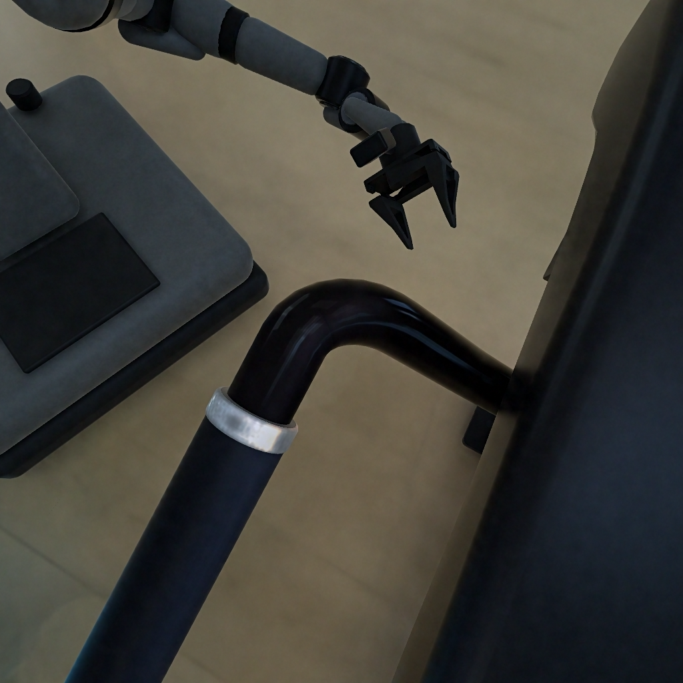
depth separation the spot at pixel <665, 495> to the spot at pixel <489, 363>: 69 millimetres
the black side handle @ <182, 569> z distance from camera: 147 millimetres
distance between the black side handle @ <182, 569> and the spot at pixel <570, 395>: 142 millimetres
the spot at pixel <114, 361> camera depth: 600 millimetres
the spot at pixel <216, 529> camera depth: 149 millimetres
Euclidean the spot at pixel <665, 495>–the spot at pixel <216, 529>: 147 millimetres
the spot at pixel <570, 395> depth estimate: 149 millimetres
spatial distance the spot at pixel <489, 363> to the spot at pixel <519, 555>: 88 millimetres
